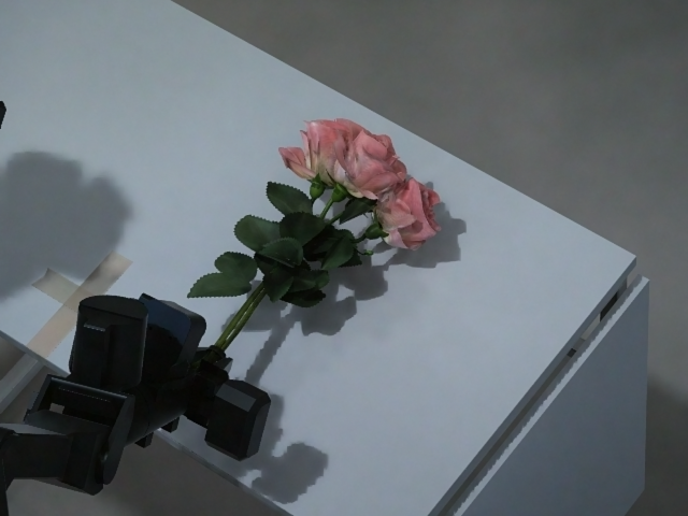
The distance from the camera to the pink rose bouquet seen at [324, 165] is 2.42 m.
From the lens, point [369, 166] is about 2.37 m away.
Straight-line distance, the pink rose bouquet seen at [324, 165] to point [294, 380]: 0.20 m.
In this image, the depth of point [32, 233] is roughly 2.50 m.
In this image, the depth of point [174, 455] is roughly 3.21 m.
The Euclidean distance from point [32, 233] to point [318, 493] measures 0.40 m.
